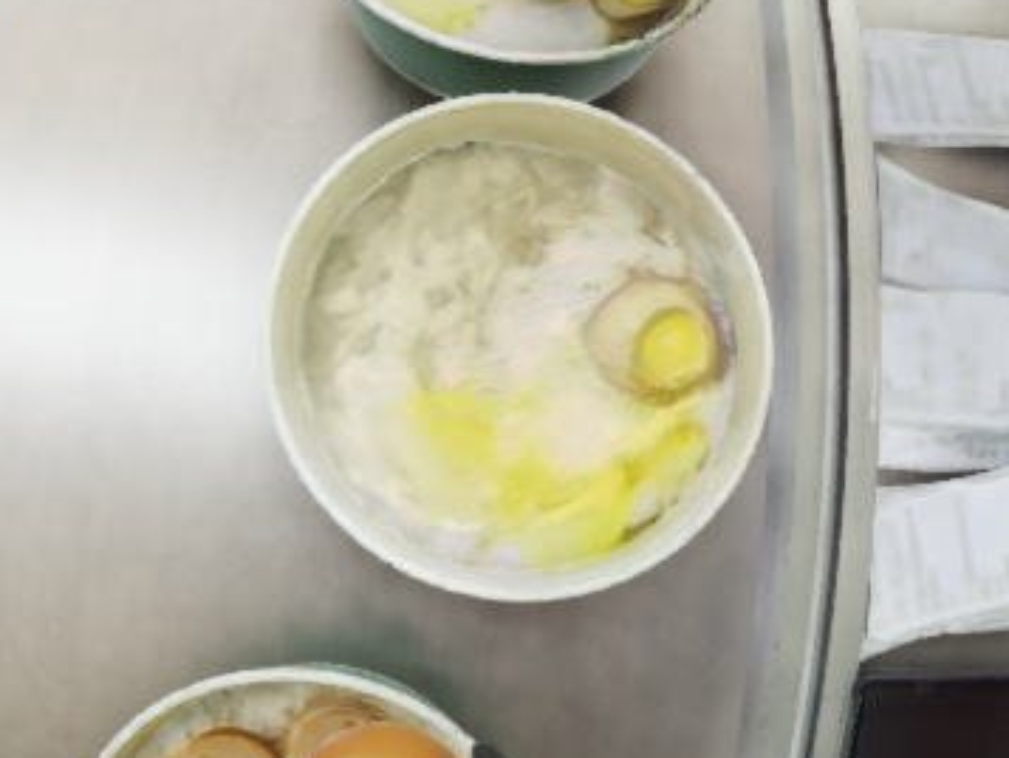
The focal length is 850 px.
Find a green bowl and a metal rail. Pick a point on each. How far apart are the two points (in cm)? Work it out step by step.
Green bowl: at (682, 182), depth ≈ 25.7 cm
Metal rail: at (823, 332), depth ≈ 29.6 cm
Difference across the image ≈ 8.3 cm
Depth difference = 29.6 − 25.7 = 3.9 cm
Straight-line distance = √(difference across the image² + depth difference²) = √(8.3² + 3.9²) = 9.2 cm
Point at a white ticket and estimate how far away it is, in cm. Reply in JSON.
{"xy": [931, 224], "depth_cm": 31.0}
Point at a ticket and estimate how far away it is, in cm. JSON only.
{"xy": [990, 561], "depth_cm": 29.1}
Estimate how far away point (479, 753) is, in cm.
10.1
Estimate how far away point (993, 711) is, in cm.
30.0
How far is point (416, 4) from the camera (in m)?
0.28
